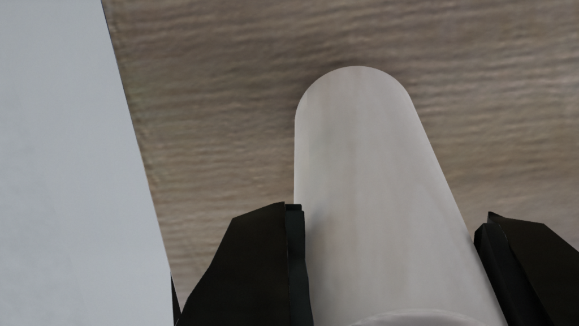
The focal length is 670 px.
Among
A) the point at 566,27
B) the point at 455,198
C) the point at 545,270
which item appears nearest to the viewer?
the point at 545,270

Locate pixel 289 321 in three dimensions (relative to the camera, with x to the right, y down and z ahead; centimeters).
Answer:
(0.0, 1.8, 7.7)

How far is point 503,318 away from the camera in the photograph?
85 mm

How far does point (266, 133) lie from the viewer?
0.195 m

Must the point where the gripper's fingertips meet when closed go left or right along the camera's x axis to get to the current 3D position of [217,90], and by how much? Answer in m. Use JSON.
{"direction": "left", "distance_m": 0.035}

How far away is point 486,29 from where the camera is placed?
18.0 cm

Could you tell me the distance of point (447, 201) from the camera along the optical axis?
10.8 cm

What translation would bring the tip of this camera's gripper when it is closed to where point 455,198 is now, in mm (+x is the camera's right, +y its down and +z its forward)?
(35, -7, 95)

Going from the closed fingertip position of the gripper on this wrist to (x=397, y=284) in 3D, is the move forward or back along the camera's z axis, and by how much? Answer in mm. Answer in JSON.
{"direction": "back", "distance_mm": 27}

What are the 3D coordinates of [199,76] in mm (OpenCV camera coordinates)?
(-25, -24, 188)

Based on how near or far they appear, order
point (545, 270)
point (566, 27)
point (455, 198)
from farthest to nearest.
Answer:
point (455, 198)
point (566, 27)
point (545, 270)

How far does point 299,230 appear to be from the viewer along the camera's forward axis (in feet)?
0.312

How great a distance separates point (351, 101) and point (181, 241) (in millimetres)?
96

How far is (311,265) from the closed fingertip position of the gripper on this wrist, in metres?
0.018

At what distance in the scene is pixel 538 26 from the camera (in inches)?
7.05

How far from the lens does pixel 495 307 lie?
8.4cm

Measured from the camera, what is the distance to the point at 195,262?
0.710 feet

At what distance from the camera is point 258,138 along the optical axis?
19.6 centimetres

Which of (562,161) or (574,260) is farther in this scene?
(562,161)

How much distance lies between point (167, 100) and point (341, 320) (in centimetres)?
12.5

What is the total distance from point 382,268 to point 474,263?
0.015 m

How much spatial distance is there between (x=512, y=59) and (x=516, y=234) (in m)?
0.099

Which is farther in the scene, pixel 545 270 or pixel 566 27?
pixel 566 27

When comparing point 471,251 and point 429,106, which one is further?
point 429,106

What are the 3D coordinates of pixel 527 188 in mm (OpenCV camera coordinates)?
(71, 7, 201)

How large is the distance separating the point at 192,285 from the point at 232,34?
0.085 m

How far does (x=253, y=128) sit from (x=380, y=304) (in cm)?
12.1
